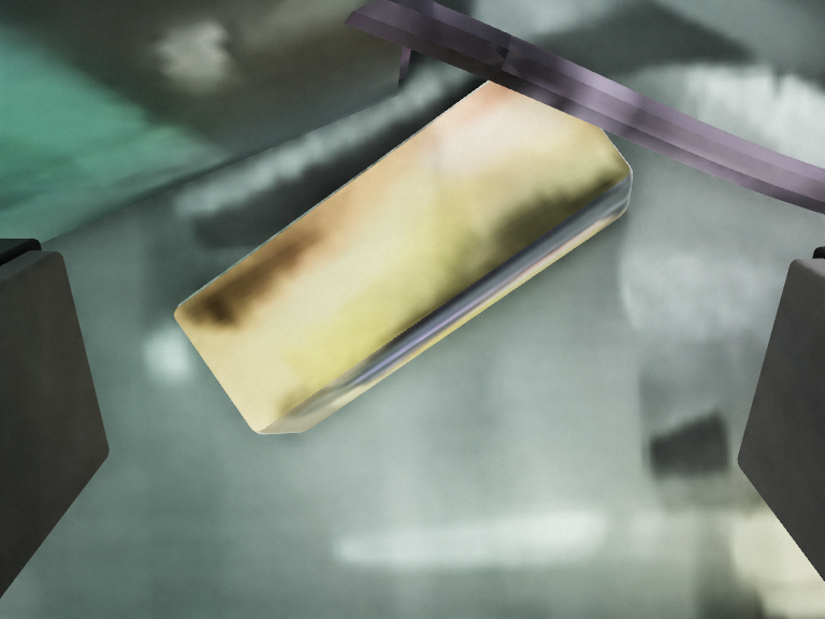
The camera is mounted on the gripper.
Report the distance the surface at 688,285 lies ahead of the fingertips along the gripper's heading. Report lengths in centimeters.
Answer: approximately 3.1 cm
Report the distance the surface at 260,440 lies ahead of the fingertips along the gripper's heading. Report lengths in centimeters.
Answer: approximately 2.2 cm
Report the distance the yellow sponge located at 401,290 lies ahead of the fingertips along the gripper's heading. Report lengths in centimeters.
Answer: approximately 1.7 cm
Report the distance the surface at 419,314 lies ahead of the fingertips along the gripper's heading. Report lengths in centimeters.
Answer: approximately 1.7 cm
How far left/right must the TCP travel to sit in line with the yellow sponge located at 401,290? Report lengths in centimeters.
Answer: left 0.3 cm
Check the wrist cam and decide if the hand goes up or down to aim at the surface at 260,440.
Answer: down
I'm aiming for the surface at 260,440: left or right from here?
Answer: left
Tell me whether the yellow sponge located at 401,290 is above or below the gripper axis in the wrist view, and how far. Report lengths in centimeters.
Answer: up 0.2 cm
